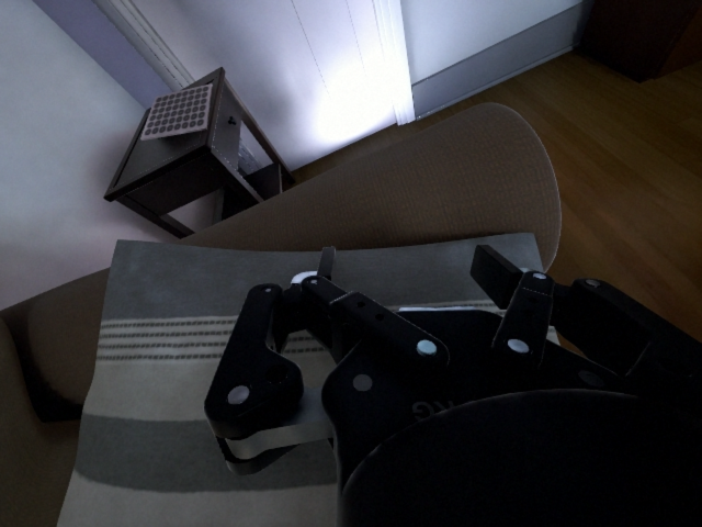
pixel column 297, row 157 vs the dotted square sheet near column 194, row 104, which is further away
pixel column 297, row 157

At what distance from the camera does pixel column 94, row 143 appear in centimeters? Leave out the unit.
86.0

How far is pixel column 297, row 157 located from the dotted square sheet near column 194, row 104 in centimeters? Leave out the unit.
67.1

what is distance of pixel column 542, row 119 to the camera
Answer in centimeters. Leave out the unit.
112.4

Please report the distance between the lens and pixel column 51, row 154. Answer in centimeters. Leave out the unit.
72.6

Estimate the camera's range to pixel column 678, row 208. Answer in centimeters. Leave out the unit.
79.1

What distance separates pixel column 10, row 178 from the camera in centimeters? Leave out the unit.
62.6

How long would a straight line from pixel column 542, row 119 to pixel column 10, row 178 be in centimeters? Leave out the unit.
183.3

